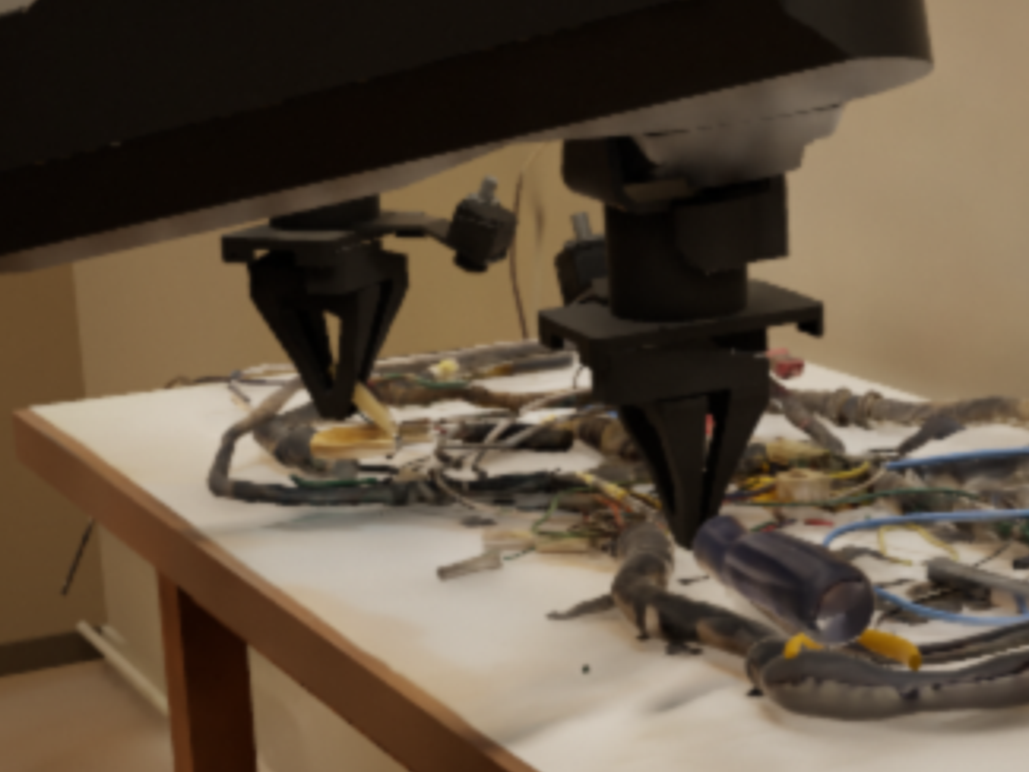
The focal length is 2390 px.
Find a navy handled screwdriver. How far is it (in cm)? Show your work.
Position in the image: (777, 577)
Edge pixels: (766, 606), (806, 541)
Apparent size = √((806 − 766)² + (606 − 541)²) = 76 px
Actual size ≈ 2.9 cm
Depth = focal length × actual size / apparent size = 2390 × 2.9 / 76 = 91.2 cm
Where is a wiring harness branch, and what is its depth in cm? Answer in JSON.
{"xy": [862, 412], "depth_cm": 150.6}
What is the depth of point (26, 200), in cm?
71.3
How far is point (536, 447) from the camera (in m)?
1.475
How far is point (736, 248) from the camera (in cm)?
93.2
